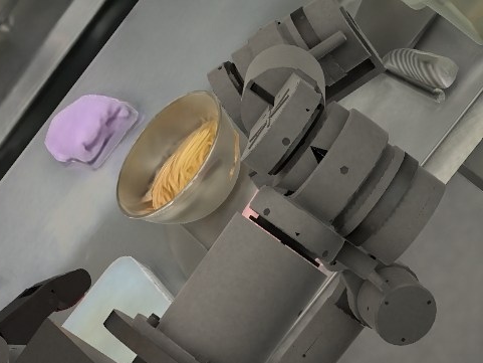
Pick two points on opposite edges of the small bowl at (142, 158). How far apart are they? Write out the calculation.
True size ~ 16.0 cm
Edge pixels: (130, 218), (228, 119)
Apparent size = sqrt((228 - 130)**2 + (218 - 119)**2) = 139 px
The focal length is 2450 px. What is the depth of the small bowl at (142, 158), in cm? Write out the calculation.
Distance = focal length * true size / apparent size = 2450 * 16.0 / 139 = 282.0 cm
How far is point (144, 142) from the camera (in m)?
2.897
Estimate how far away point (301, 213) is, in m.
1.997
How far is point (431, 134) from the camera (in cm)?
258.1
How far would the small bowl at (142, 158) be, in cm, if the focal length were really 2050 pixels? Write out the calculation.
Distance = focal length * true size / apparent size = 2050 * 16.0 / 139 = 236.0 cm
